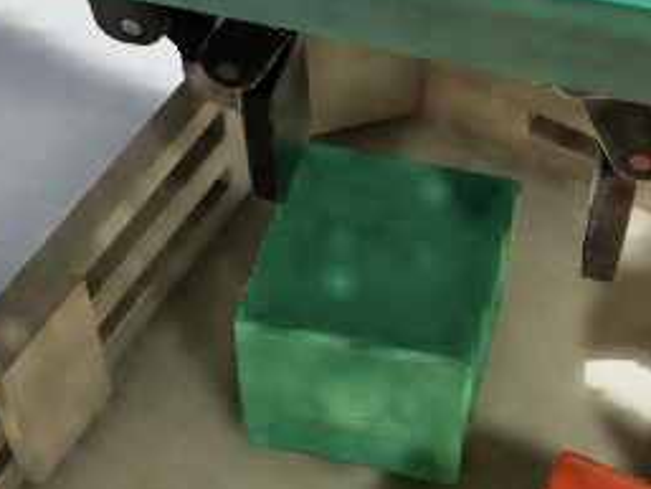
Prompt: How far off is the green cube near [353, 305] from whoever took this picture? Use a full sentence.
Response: Seen from the camera, the green cube near [353, 305] lies at a depth of 0.330 metres.

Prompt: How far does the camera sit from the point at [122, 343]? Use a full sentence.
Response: The estimated depth of the point at [122, 343] from the camera is 0.380 metres.

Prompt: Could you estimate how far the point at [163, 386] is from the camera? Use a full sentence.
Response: Relative to the camera, the point at [163, 386] sits at a depth of 0.377 metres.

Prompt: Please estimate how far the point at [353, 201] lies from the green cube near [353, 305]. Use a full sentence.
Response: In the real scene, the point at [353, 201] and the green cube near [353, 305] are separated by 0.029 metres, point to point.

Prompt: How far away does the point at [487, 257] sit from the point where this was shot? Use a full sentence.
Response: The point at [487, 257] sits 0.333 metres from the camera.

